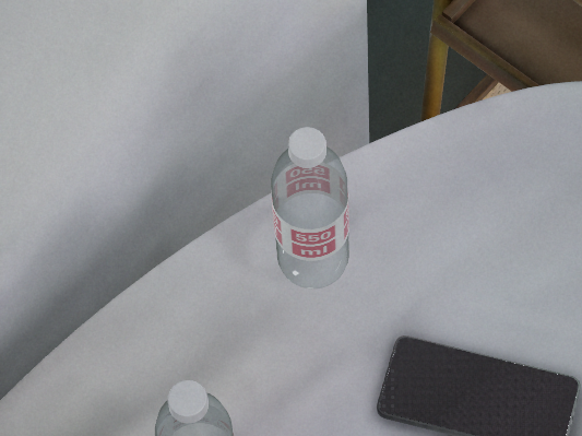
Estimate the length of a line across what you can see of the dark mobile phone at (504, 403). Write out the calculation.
True span ≈ 15.9 cm
Opposite edges: (385, 374), (571, 420)
Span in the image = sqrt((571 - 385)^2 + (420 - 374)^2) = 192 px
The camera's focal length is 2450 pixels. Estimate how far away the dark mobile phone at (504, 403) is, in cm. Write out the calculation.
Depth = focal length * true span / span in the image = 2450 * 15.9 / 192 = 202.9 cm
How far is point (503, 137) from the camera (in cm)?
215.8
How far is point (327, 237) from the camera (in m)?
2.003
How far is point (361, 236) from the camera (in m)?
2.117
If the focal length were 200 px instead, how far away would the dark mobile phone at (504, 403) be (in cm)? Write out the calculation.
Depth = focal length * true span / span in the image = 200 * 15.9 / 192 = 16.6 cm
